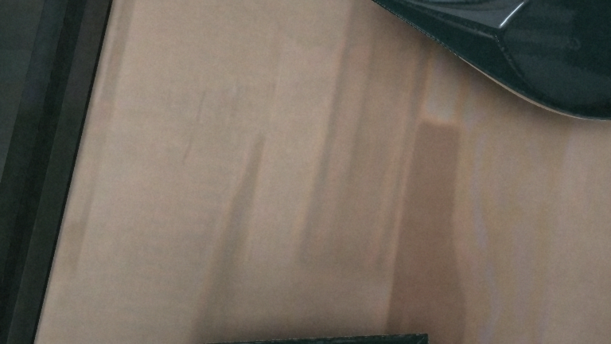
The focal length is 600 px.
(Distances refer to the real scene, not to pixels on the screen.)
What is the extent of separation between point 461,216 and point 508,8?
2.49 inches

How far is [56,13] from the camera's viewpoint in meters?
0.181

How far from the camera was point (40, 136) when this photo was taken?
0.596ft

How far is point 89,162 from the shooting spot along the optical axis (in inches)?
6.90

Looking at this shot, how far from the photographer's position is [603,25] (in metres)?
0.179

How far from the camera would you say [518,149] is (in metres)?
0.176

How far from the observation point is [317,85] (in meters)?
0.178

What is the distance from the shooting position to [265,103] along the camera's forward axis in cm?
17.7

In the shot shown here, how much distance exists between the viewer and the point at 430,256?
17.2 centimetres

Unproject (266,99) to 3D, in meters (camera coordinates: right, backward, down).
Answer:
(-0.011, -0.177, -0.021)

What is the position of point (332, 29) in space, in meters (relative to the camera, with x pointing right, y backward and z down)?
(0.008, -0.180, -0.043)

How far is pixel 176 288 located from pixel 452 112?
0.095m

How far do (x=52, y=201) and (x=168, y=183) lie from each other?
0.112 ft

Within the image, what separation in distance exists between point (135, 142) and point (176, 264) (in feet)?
0.124

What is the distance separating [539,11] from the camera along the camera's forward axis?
0.179m

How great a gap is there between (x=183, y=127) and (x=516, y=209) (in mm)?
100

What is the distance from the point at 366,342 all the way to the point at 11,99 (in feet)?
3.411

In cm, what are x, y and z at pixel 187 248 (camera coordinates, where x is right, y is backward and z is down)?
(-3.4, -17.2, 2.2)
